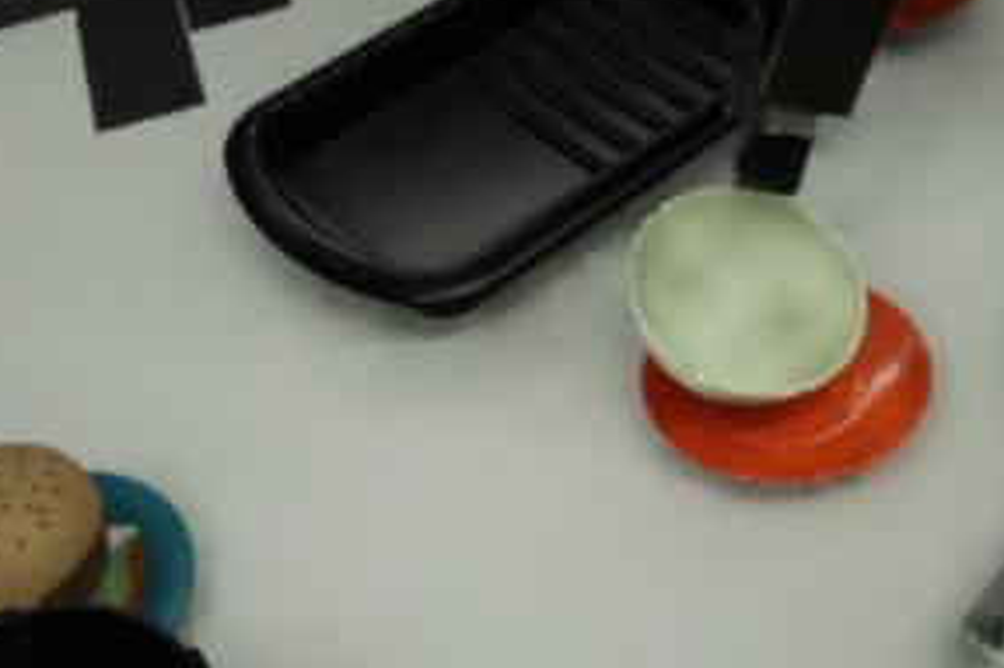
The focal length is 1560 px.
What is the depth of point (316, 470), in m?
0.547
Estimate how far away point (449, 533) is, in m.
0.521
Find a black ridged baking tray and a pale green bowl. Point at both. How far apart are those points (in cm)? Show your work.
Black ridged baking tray: pixel (571, 68), depth ≈ 68.0 cm
Pale green bowl: pixel (764, 264), depth ≈ 55.7 cm
Difference across the image ≈ 11.2 cm
Depth difference = 68.0 - 55.7 = 12.3 cm
Total distance = √(difference across the image² + depth difference²) = √(11.2² + 12.3²) = 16.6 cm
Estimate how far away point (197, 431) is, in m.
0.565
